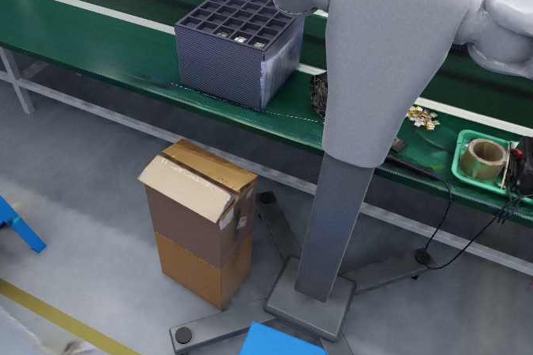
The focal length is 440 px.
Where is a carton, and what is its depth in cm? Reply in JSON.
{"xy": [205, 276], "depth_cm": 156.7}
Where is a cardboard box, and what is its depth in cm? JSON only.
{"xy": [207, 196], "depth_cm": 128.8}
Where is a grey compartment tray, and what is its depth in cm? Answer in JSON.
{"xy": [262, 27], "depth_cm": 124.1}
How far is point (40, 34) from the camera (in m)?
1.572
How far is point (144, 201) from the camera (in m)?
2.046
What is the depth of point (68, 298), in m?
1.705
